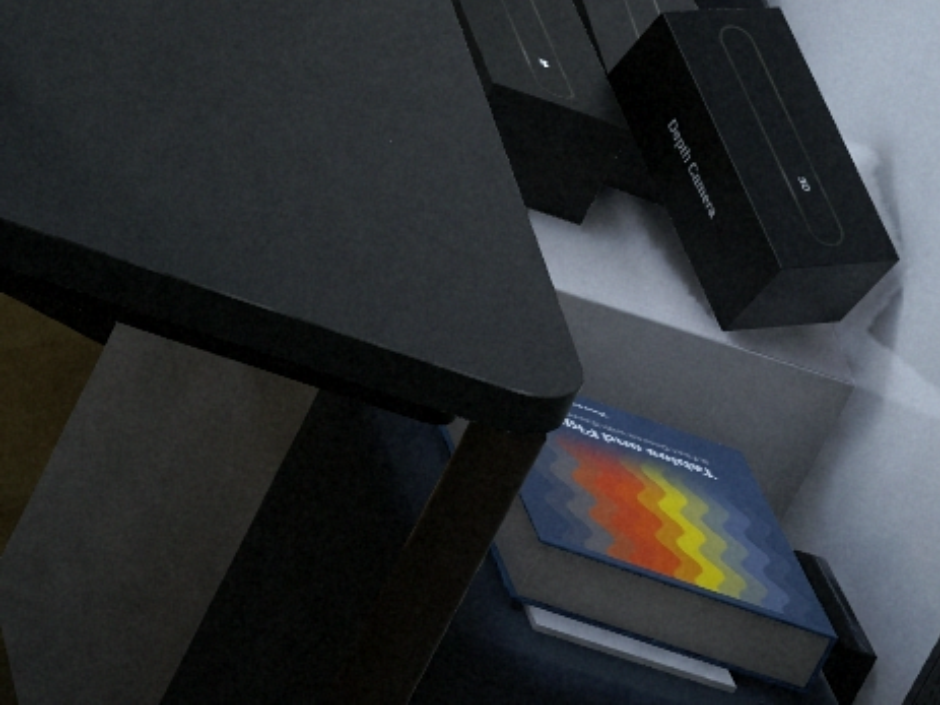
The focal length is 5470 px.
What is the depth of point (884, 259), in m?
3.526
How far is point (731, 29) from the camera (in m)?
3.578
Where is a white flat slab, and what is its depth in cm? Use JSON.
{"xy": [652, 653], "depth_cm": 321.2}
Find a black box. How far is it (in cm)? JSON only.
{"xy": [762, 145], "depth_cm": 352.8}
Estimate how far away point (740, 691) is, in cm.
323.6
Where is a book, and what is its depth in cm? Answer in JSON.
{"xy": [654, 578], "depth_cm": 320.2}
